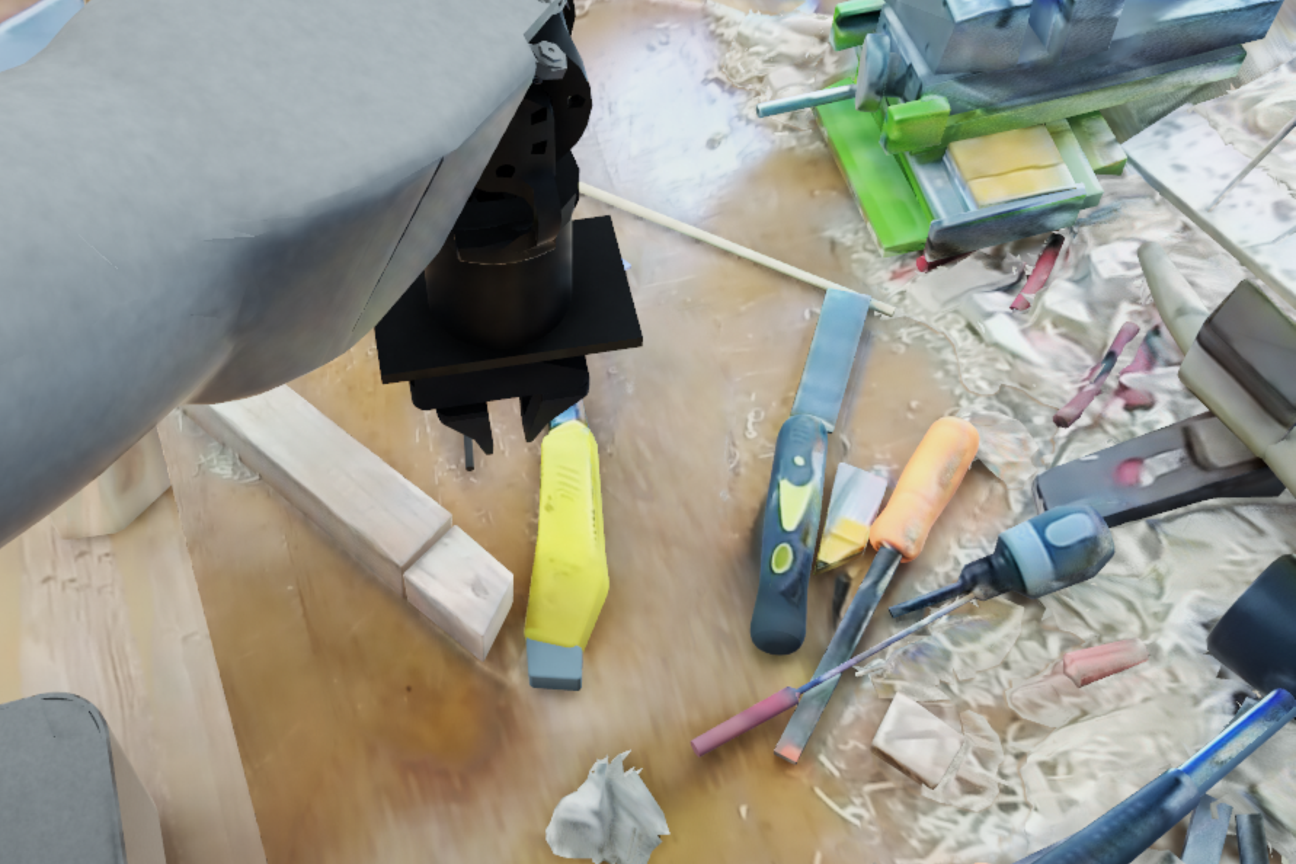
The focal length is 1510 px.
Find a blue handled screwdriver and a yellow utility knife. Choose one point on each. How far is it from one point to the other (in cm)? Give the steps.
Blue handled screwdriver: pixel (1066, 553), depth ≈ 69.2 cm
Yellow utility knife: pixel (563, 570), depth ≈ 71.1 cm
Gap across the image ≈ 23.1 cm
Depth gap = 71.1 - 69.2 = 1.9 cm
Straight-line distance = √(gap across the image² + depth gap²) = √(23.1² + 1.9²) = 23.2 cm
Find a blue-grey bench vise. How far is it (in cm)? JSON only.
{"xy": [1008, 72], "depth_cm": 81.4}
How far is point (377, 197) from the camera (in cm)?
37.8
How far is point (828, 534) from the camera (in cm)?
73.0
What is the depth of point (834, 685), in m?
0.68
